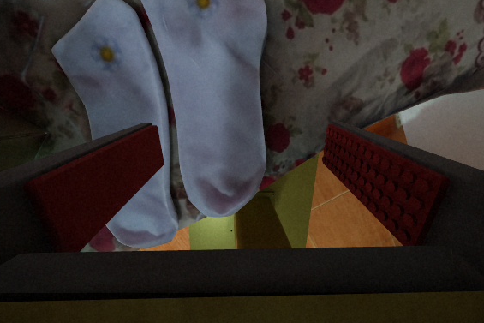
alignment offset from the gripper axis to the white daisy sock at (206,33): Left 3.3 cm / up 7.1 cm
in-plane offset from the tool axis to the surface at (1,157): Left 20.7 cm / down 3.0 cm
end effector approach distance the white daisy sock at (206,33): 9.1 cm
